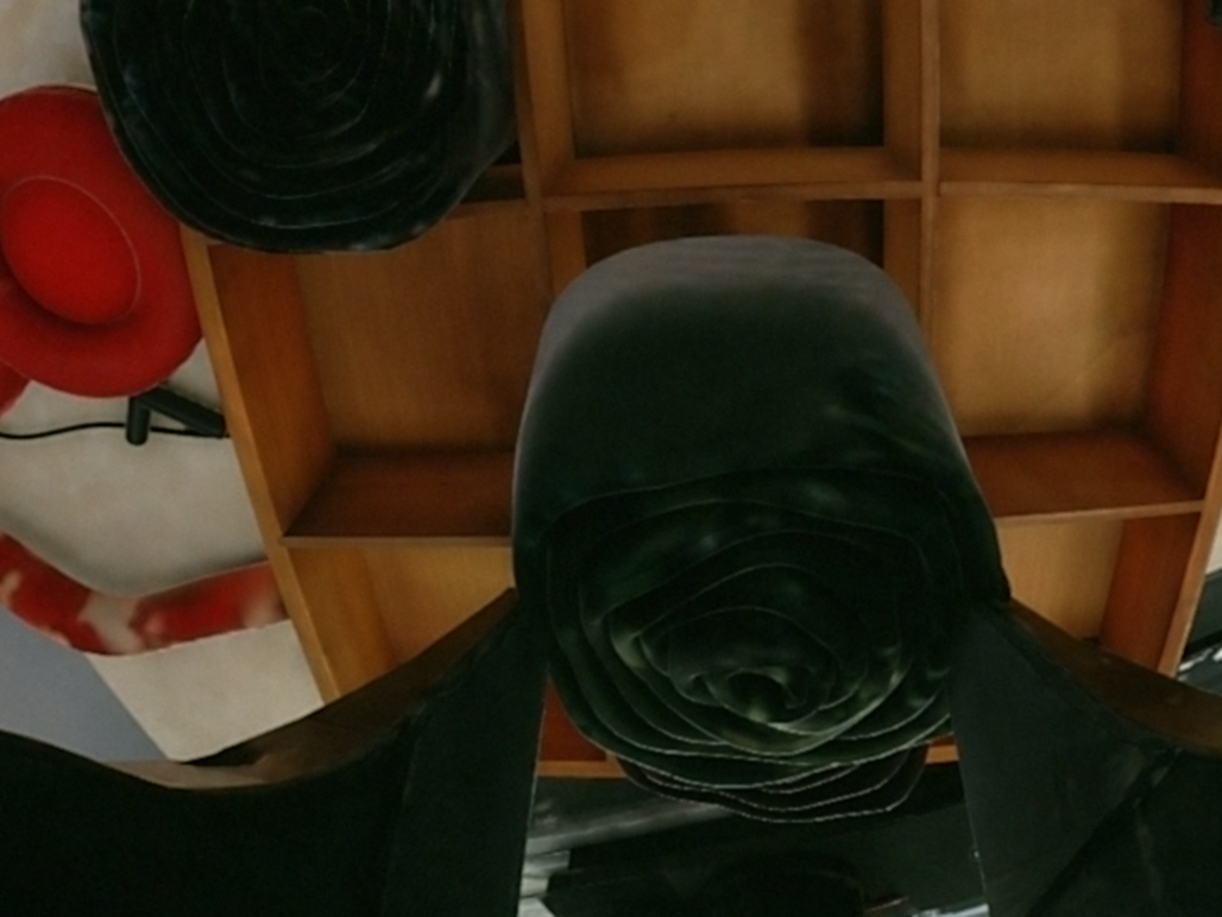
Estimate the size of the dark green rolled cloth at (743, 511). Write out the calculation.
True size ≈ 9.8 cm
Edges: (678, 240), (807, 773)
Apparent size = √((807 - 678)² + (773 - 240)²) = 548 px
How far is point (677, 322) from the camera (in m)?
0.137
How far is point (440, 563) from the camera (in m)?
0.277
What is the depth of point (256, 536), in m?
0.281
